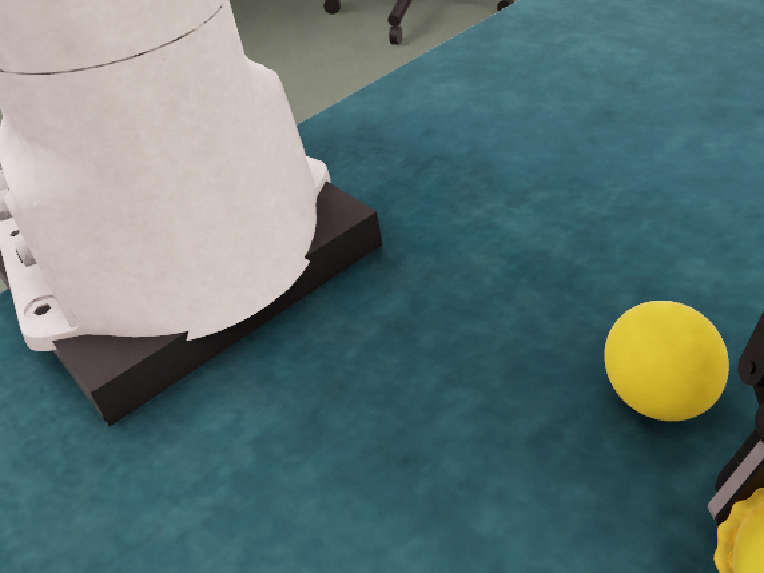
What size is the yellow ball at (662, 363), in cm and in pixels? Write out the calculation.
True size: about 4.8 cm
Edges: (625, 401), (707, 319)
Size in the image = sqrt((707 - 625)^2 + (401 - 319)^2) = 116 px
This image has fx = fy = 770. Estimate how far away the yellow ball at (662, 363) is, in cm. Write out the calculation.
Distance from the camera = focal length * true size / size in the image = 770 * 4.8 / 116 = 31.9 cm
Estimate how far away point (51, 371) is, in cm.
39.6
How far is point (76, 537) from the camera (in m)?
0.318
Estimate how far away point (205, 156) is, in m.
0.345
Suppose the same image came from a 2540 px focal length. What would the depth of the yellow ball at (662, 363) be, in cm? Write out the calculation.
Distance from the camera = focal length * true size / size in the image = 2540 * 4.8 / 116 = 105.1 cm
